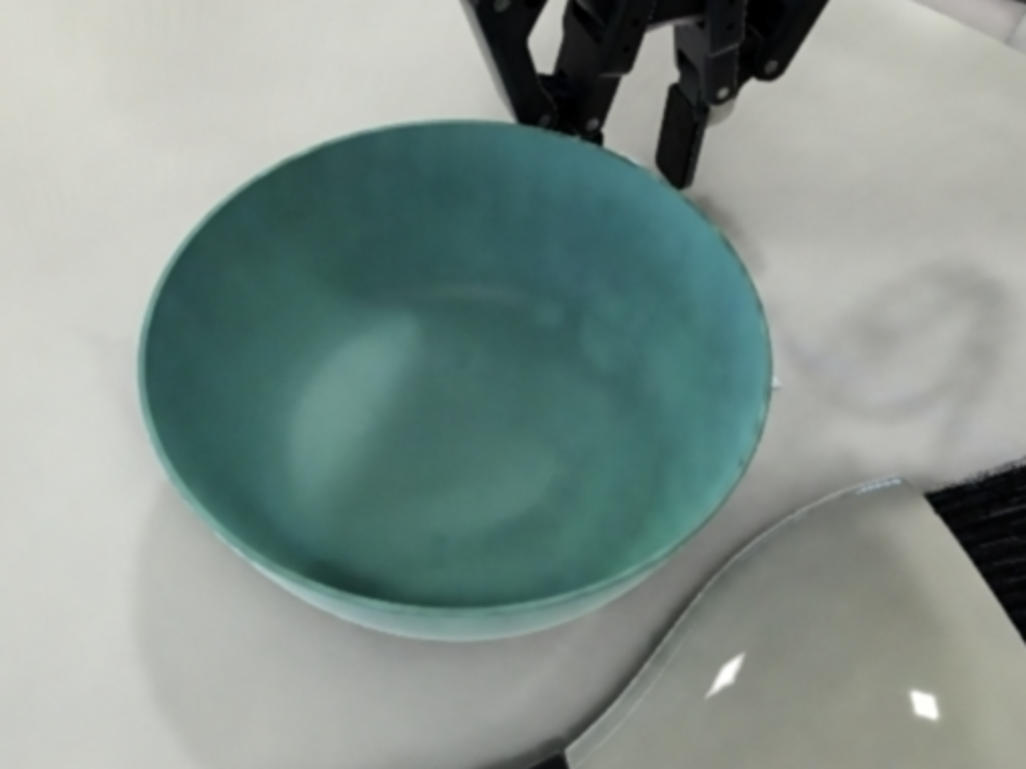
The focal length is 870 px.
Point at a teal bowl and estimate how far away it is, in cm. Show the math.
Position in the image: (504, 468)
Opposite edges: (257, 568), (653, 172)
Size in the image = √((653 − 257)² + (568 − 172)²) = 560 px
Actual size ≈ 16.9 cm
Distance from the camera = focal length × actual size / size in the image = 870 × 16.9 / 560 = 26.3 cm
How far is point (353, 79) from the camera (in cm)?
40.8
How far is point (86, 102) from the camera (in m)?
0.400
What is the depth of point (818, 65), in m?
0.411
